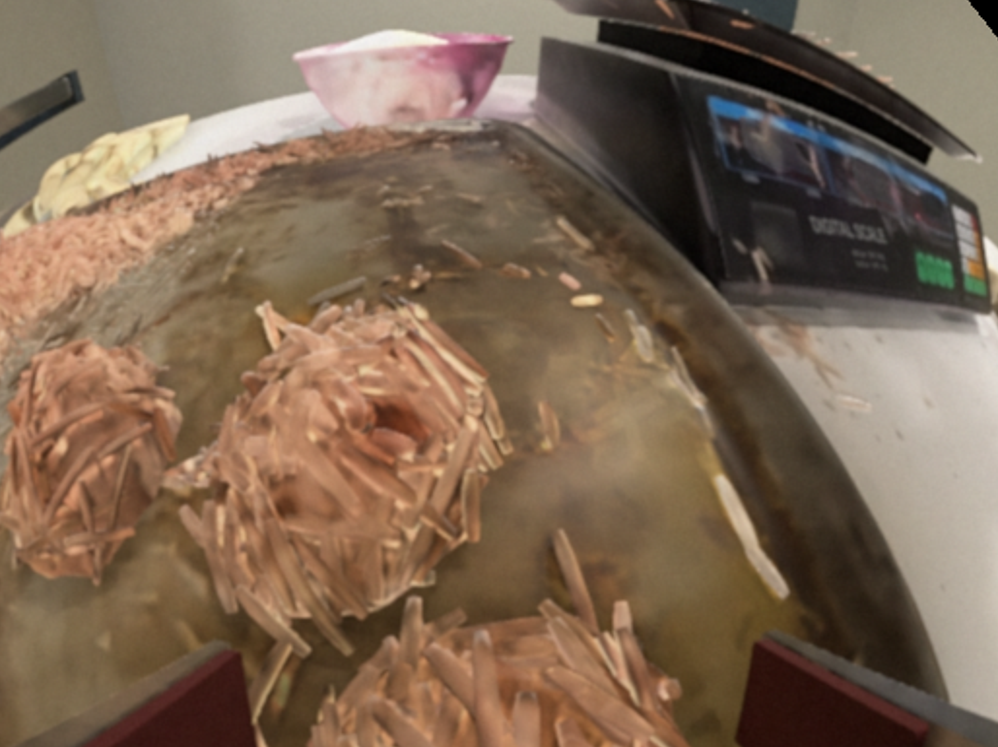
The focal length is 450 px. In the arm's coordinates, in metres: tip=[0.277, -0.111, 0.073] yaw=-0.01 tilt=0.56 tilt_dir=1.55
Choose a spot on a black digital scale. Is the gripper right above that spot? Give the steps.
Black digital scale: at (795, 142)
Where the gripper would land: (500, 726)
Error right in the image ≈ 0.143 m
Error up in the image ≈ 0.191 m
Image right, in the arm's axes = (cos(yaw), sin(yaw)) = (cos(-0.01), sin(-0.01)) = (1.000, -0.010)
Image up, in the arm's axes = (-sin(yaw), cos(yaw)) = (0.010, 1.000)
Move = error right × image right + error up × image up = 0.143 × (1.000, -0.010) + 0.191 × (0.010, 1.000) = (0.145, 0.190) m
New position = tip + move = (0.277, -0.111) + (0.145, 0.190) = (0.422, 0.079) m
Length of the move = √(0.145² + 0.190²) = 0.239 m
Lined up (within 0.02 m)? 0.239 ≥ 0.02, so no
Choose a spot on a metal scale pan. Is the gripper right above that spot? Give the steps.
Metal scale pan: at (694, 14)
Where the gripper would land: (500, 726)
Error right in the image ≈ 0.090 m
Error up in the image ≈ 0.217 m
Image right, in the arm's axes = (cos(yaw), sin(yaw)) = (cos(-0.01), sin(-0.01)) = (1.000, -0.010)
Image up, in the arm's axes = (-sin(yaw), cos(yaw)) = (0.010, 1.000)
Move = error right × image right + error up × image up = 0.090 × (1.000, -0.010) + 0.217 × (0.010, 1.000) = (0.092, 0.216) m
New position = tip + move = (0.277, -0.111) + (0.092, 0.216) = (0.369, 0.105) m
Length of the move = √(0.092² + 0.216²) = 0.235 m
Lined up (within 0.02 m)? 0.235 ≥ 0.02, so no
